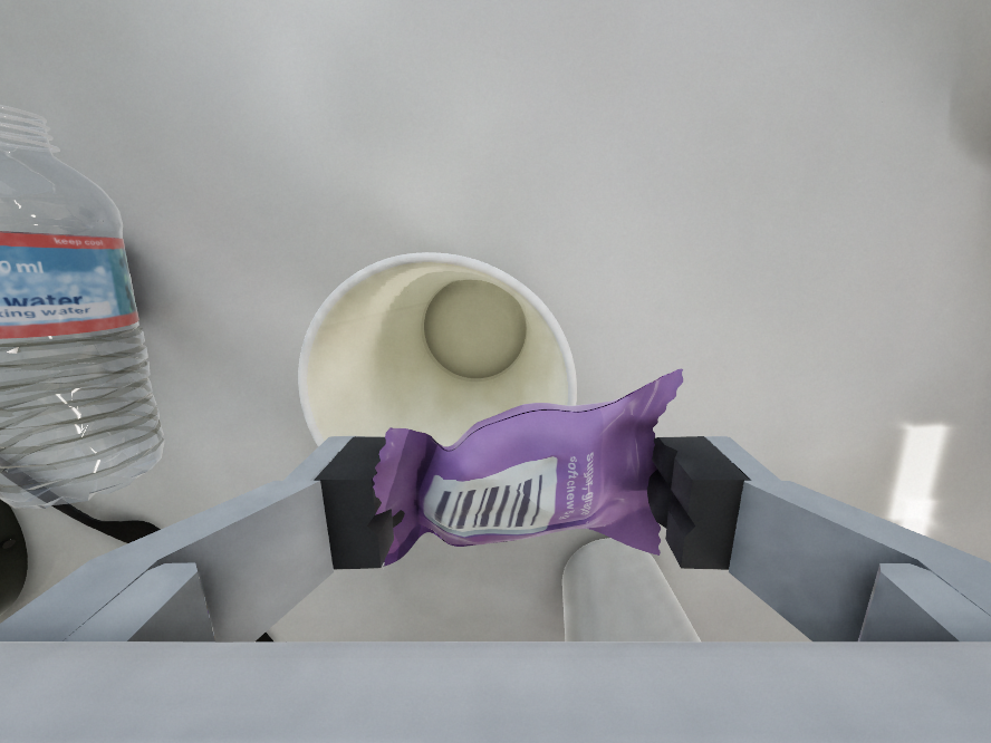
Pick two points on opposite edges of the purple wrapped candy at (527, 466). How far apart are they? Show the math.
Physical span ≈ 5.4 cm
Opposite edges: (377, 473), (652, 462)
Apparent span = √((652 − 377)² + (473 − 462)²) = 275 px
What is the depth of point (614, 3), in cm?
18.0
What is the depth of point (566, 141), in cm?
19.5
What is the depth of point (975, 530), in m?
0.255
